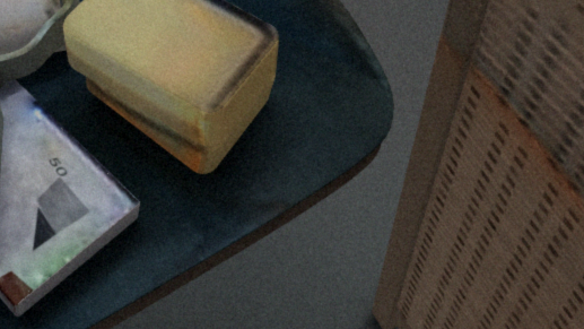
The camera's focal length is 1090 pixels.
Question: Distance between the pale yellow block near 227,67 and point 223,3 please
Reply in plain English.
Answer: It's about 43 mm.

Question: How far does the camera sit from point 436,219? Reply in plain English.
Answer: Somewhere near 1056 mm.

Question: Distance, point 465,249 to point 27,43? Reply in plain English.
Answer: roughly 520 mm

Question: For point 470,325 and the pale yellow block near 227,67, which is farther from the camera? Reply in plain English.
Answer: Point 470,325 is the farther one.

Question: Say the depth of point 27,43. Reply in plain English.
Answer: I'd estimate 639 mm.

Question: Tell me if point 465,249 is nearer to the camera than 1500 mm.
Answer: Yes

Question: Point 470,325 is how far from point 233,127? Reply in plain English.
Answer: Looks like 568 mm.

Question: Say whether point 465,287 sits closer to the lens than point 223,3 does.
Answer: No

